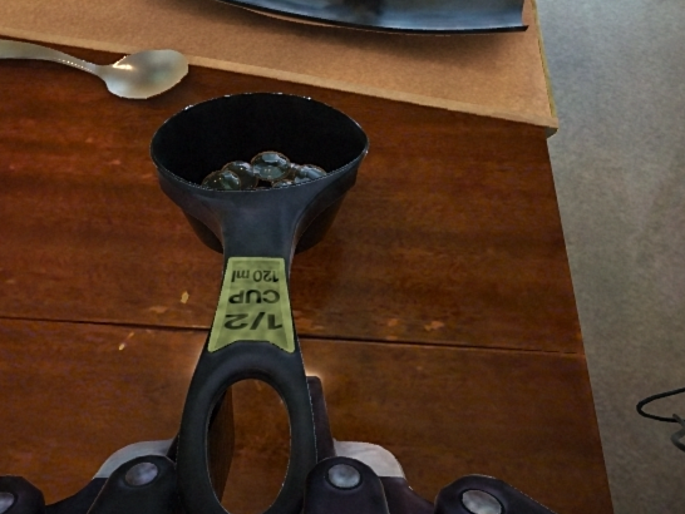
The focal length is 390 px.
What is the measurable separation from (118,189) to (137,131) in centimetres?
4.2

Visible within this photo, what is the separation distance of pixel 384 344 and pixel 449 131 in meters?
0.135

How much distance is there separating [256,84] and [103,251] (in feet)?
0.463

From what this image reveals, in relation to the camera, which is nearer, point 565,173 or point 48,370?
point 48,370

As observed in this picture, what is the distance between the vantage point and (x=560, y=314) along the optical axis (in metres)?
0.215

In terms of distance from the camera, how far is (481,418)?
0.643 feet

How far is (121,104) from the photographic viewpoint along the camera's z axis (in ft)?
0.772

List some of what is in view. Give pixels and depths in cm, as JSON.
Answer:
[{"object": "metal spoon", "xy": [158, 75], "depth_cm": 23.9}, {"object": "black measuring cup", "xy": [256, 321], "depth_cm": 8.0}]

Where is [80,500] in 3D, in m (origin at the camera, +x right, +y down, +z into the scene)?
(-0.042, 0.039, 0.058)

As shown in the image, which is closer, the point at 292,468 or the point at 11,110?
the point at 292,468

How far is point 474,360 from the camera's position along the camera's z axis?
204 mm

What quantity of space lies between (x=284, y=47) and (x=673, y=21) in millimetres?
1643

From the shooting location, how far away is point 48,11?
10.00 inches

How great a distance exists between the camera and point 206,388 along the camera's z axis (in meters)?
0.068

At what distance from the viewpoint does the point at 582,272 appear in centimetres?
106.0

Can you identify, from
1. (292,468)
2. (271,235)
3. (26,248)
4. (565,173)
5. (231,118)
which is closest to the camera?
(292,468)

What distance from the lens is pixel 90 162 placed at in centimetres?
22.1

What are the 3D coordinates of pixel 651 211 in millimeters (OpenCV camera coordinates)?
(795, -123, 1130)
